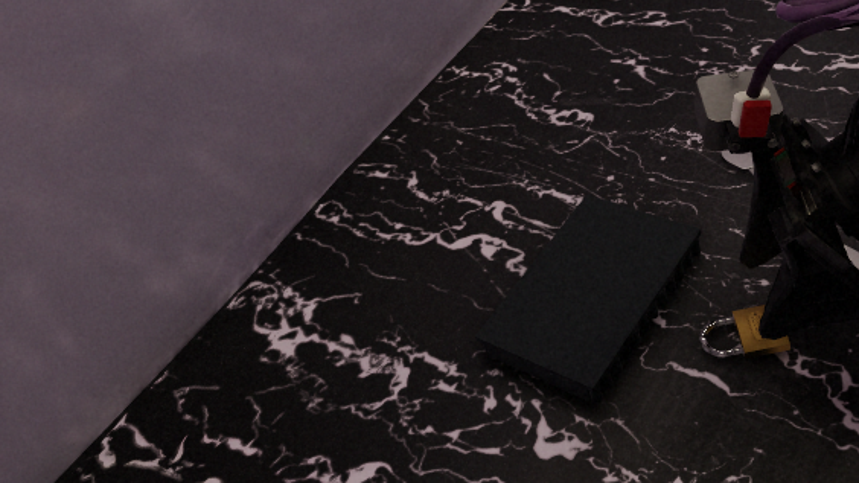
1. Tell me how wide the black box seen at (631, 264) is. Report lengths in mm.
About 105 millimeters.
2. Depth reading at the brass padlock seen at (751, 343)? Report lengths in mm.
About 628 millimeters.
